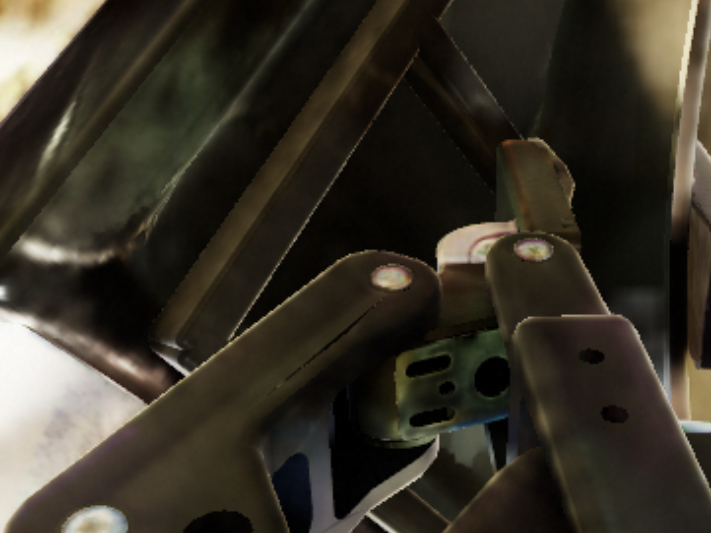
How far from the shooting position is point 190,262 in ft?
0.689

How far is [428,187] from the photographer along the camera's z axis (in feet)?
0.847

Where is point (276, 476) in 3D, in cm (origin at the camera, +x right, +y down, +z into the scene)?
(-0.8, 2.3, 11.0)

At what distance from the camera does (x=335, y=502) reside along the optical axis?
0.120 m

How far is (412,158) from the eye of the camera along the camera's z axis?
0.253 m

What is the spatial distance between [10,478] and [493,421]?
2.93 inches

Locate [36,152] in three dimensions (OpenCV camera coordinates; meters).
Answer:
(-0.053, -0.019, 0.172)

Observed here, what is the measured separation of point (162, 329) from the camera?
0.164 m

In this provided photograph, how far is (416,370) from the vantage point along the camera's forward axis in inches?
4.71

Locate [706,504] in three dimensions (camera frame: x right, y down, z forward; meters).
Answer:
(0.028, 0.019, 0.078)

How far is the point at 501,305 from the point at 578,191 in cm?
5.5

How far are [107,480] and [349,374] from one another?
3.0 cm

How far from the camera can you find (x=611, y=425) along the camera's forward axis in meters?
0.086

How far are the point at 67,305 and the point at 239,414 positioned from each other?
0.240ft

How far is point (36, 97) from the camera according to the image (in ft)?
0.625

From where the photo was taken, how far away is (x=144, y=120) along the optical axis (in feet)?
0.546

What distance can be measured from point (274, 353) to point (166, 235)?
0.098 meters
